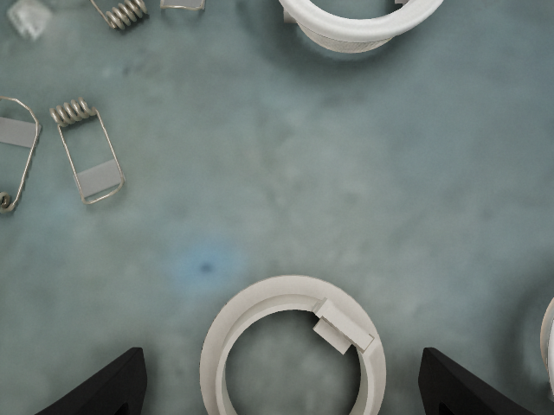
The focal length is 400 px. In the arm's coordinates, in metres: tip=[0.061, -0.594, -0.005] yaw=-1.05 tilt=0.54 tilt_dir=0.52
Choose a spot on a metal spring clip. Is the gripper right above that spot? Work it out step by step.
Metal spring clip: at (92, 186)
Going straight down, the gripper lands at: (282, 352)
Gap right in the image: about -0.067 m
Gap up in the image: about 0.057 m
Image right, in the arm's axes = (cos(yaw), sin(yaw)) = (cos(-1.05), sin(-1.05)) = (0.498, -0.867)
Image up, in the arm's axes = (-sin(yaw), cos(yaw)) = (0.867, 0.498)
Move = gap right * image right + gap up * image up = -0.067 * (0.498, -0.867) + 0.057 * (0.867, 0.498) = (0.016, 0.086) m
Goal = tip + move = (0.061, -0.594) + (0.016, 0.086) = (0.077, -0.508) m
Length of the move = sqrt(0.016^2 + 0.086^2) = 0.087 m
Lined up (within 0.02 m)? 0.087 >= 0.02, so no
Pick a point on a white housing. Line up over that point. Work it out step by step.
White housing: at (391, 24)
Going straight down, the gripper lands at: (282, 352)
Gap right in the image: about 0.033 m
Gap up in the image: about 0.102 m
Image right, in the arm's axes = (cos(yaw), sin(yaw)) = (cos(-1.05), sin(-1.05)) = (0.498, -0.867)
Image up, in the arm's axes = (-sin(yaw), cos(yaw)) = (0.867, 0.498)
Move = gap right * image right + gap up * image up = 0.033 * (0.498, -0.867) + 0.102 * (0.867, 0.498) = (0.105, 0.022) m
Goal = tip + move = (0.061, -0.594) + (0.105, 0.022) = (0.166, -0.572) m
Length of the move = sqrt(0.105^2 + 0.022^2) = 0.107 m
Lined up already (within 0.02 m)? 0.107 >= 0.02, so no
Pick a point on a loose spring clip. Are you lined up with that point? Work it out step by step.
Loose spring clip: at (23, 132)
Going straight down, the gripper lands at: (282, 352)
Gap right in the image: about -0.092 m
Gap up in the image: about 0.077 m
Image right, in the arm's axes = (cos(yaw), sin(yaw)) = (cos(-1.05), sin(-1.05)) = (0.498, -0.867)
Image up, in the arm's axes = (-sin(yaw), cos(yaw)) = (0.867, 0.498)
Move = gap right * image right + gap up * image up = -0.092 * (0.498, -0.867) + 0.077 * (0.867, 0.498) = (0.021, 0.118) m
Goal = tip + move = (0.061, -0.594) + (0.021, 0.118) = (0.082, -0.476) m
Length of the move = sqrt(0.021^2 + 0.118^2) = 0.120 m
Lined up (within 0.02 m)? 0.120 >= 0.02, so no
